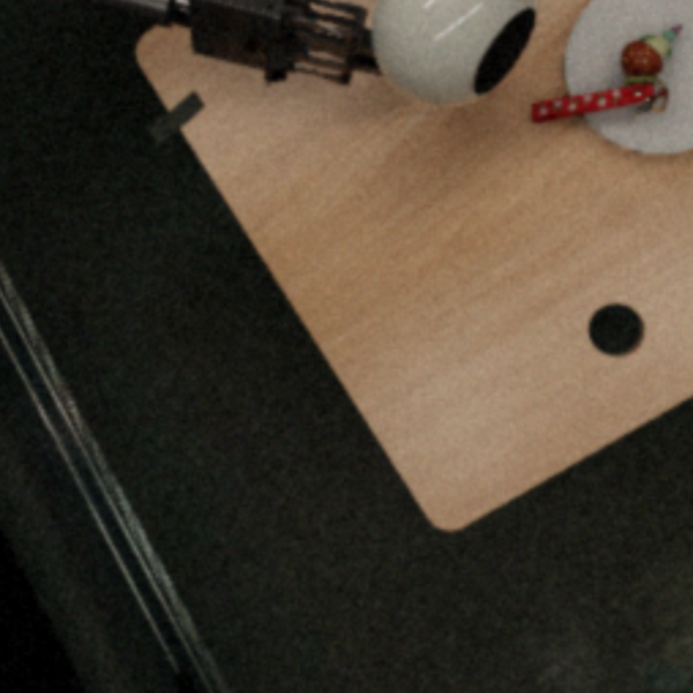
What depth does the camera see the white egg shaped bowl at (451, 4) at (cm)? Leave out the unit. 55
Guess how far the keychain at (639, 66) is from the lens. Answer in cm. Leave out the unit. 69
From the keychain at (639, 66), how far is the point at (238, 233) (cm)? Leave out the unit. 90
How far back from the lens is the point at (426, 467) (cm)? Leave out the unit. 81
